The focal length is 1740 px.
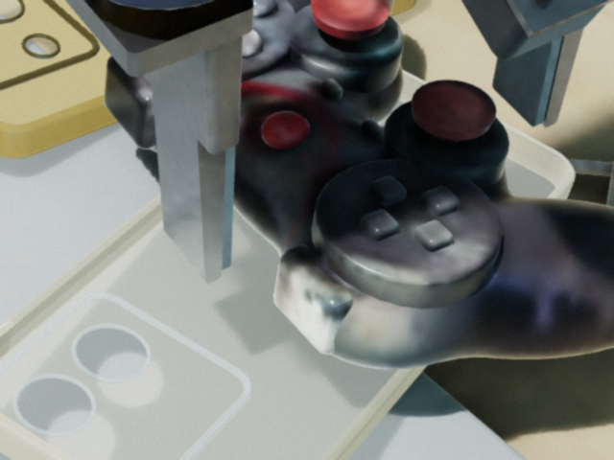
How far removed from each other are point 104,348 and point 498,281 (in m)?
0.100

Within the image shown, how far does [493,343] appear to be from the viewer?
0.405 metres

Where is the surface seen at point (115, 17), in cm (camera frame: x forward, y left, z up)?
(32.5, 3.6, 4.0)

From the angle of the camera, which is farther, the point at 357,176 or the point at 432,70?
the point at 432,70

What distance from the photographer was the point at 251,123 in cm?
42.2

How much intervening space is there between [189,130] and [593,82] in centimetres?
20.8

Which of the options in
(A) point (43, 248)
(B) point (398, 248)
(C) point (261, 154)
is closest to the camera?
(B) point (398, 248)

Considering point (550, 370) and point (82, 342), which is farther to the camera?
point (550, 370)

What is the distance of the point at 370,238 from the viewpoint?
0.392 m

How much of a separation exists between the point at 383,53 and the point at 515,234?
2.57 inches

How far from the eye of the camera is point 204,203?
0.378 meters

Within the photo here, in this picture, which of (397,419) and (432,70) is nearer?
(397,419)

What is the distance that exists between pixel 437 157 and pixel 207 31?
0.103m

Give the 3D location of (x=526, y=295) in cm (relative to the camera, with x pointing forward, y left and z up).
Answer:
(40.0, -5.0, -1.5)

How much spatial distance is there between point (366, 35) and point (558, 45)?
48 mm

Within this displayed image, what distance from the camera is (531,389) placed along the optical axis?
0.457m

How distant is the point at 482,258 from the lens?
1.285ft

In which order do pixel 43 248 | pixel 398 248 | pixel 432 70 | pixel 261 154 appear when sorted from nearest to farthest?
1. pixel 398 248
2. pixel 261 154
3. pixel 43 248
4. pixel 432 70

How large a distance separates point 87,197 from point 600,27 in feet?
0.613

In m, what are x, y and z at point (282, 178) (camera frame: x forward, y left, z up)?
(0.413, 0.006, 0.012)

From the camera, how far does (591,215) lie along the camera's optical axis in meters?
0.416

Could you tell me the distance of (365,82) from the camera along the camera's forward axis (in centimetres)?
43.7

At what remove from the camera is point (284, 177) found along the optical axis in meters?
0.413
